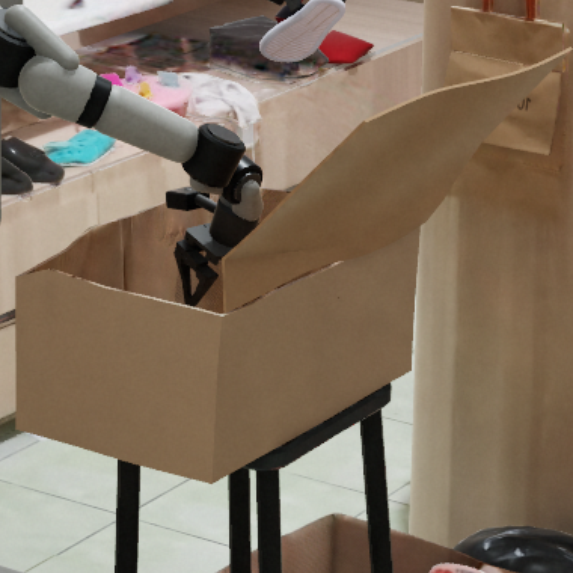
Question: Check if the brown paper bag located at (487,55) is closer to camera than the big cardboard box located at (302,326). Reply YES or NO.
Answer: NO

Question: Give me the depth of the spot at (290,252).
Answer: Roughly 3.51 metres

Question: Where along the depth axis is the spot at (168,251), counting from the camera?
Answer: Roughly 3.83 metres

Question: How far is the spot at (326,29) from where the picture was taken?
Answer: Roughly 3.70 metres

Question: What distance separates the brown paper bag located at (487,55) from the big cardboard box located at (302,326)?
Answer: Roughly 0.99 metres

Question: distance from camera to the spot at (355,350)?
Answer: Roughly 3.70 metres

